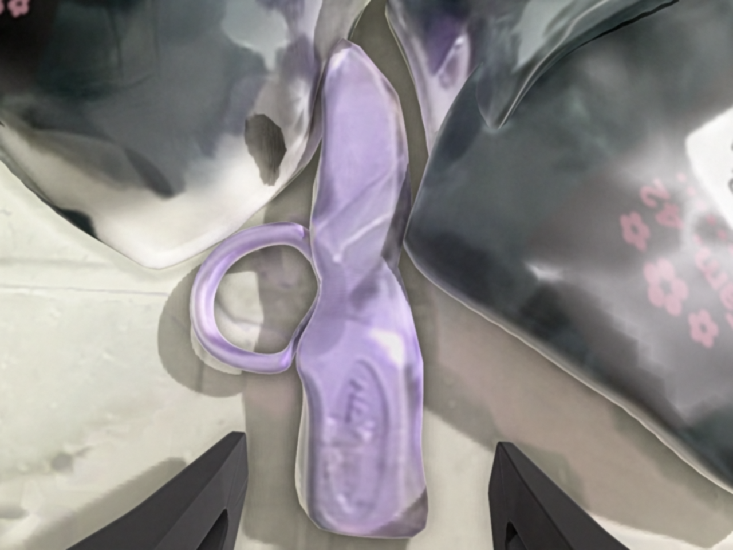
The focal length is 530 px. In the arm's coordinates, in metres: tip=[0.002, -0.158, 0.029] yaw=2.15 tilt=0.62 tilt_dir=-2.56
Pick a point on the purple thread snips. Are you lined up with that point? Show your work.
Purple thread snips: pixel (350, 372)
Spot straight below the gripper: (368, 450)
Offset right in the image ≈ -0.005 m
Offset up in the image ≈ 0.019 m
Image right, in the arm's axes = (cos(yaw), sin(yaw)) = (cos(2.15), sin(2.15)) = (-0.547, 0.837)
Image up, in the arm's axes = (-sin(yaw), cos(yaw)) = (-0.837, -0.547)
Move = offset right × image right + offset up × image up = -0.005 × (-0.547, 0.837) + 0.019 × (-0.837, -0.547) = (-0.013, -0.015) m
New position = tip + move = (0.002, -0.158) + (-0.013, -0.015) = (-0.011, -0.173) m
Distance to move = √((-0.013)² + (-0.015)²) = 0.01985 m
Lined up (within 0.02 m)? 0.01985 < 0.02, so yes
